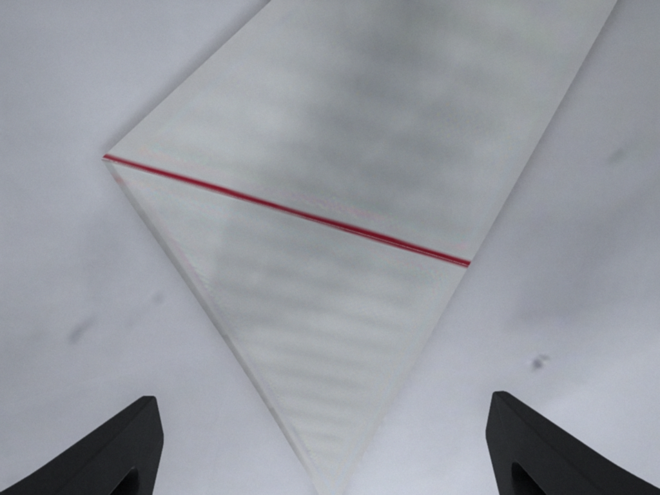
estimated depth of the spot at (520, 77) = 9.5cm
the spot at (434, 216) observed depth = 11.1cm
the spot at (274, 148) camera depth = 10.2cm
sensor-to-spot at (196, 199) distance = 10.7cm
sensor-to-spot at (368, 271) distance = 11.8cm
camera depth of the spot at (514, 87) = 9.6cm
